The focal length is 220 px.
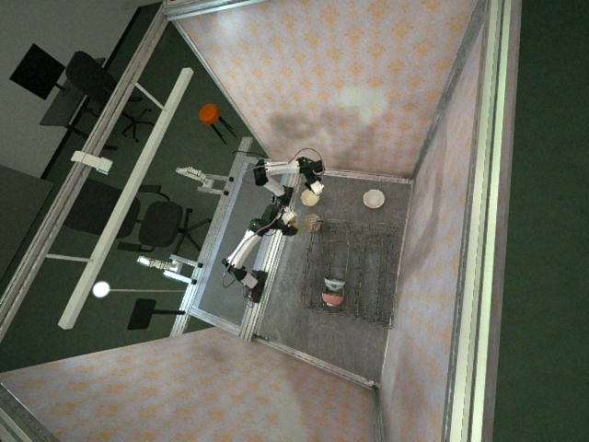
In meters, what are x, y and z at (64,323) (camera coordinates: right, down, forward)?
(-0.709, 0.317, 0.685)

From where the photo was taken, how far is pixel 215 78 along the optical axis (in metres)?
1.08

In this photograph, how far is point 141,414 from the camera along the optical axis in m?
0.59

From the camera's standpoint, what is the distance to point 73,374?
668 millimetres

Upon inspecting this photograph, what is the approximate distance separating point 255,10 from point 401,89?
0.59 meters

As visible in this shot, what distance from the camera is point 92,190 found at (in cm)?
194.1

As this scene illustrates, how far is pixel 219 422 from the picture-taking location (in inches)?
25.41

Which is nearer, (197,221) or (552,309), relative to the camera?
(552,309)

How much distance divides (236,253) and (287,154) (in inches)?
34.20

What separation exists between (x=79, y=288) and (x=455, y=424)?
0.98 m

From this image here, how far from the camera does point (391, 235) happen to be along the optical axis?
49.48 inches

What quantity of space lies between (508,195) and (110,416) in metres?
0.96

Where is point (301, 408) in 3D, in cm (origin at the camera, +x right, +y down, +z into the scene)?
(2.6, 70.4, 83.4)

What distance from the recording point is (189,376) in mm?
828

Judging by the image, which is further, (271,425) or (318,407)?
(318,407)

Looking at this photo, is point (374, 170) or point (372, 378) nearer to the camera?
point (372, 378)

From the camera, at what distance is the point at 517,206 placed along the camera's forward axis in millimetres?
1800
